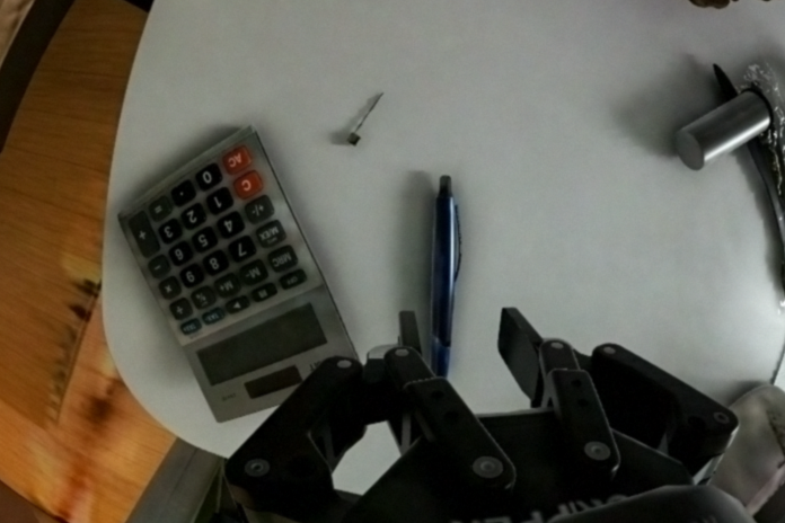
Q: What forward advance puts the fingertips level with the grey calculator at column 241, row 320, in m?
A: 0.031m
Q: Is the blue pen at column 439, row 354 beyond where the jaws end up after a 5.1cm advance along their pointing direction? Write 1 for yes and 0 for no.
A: 0
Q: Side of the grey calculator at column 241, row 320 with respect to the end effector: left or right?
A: left
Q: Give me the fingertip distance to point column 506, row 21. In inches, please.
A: 6.4in
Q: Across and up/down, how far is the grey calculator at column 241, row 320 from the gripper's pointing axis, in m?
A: 0.111m to the left / 0.011m down
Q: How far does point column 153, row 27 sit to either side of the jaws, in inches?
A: 6.6in to the left
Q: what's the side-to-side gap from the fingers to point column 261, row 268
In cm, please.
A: 9.6cm to the left
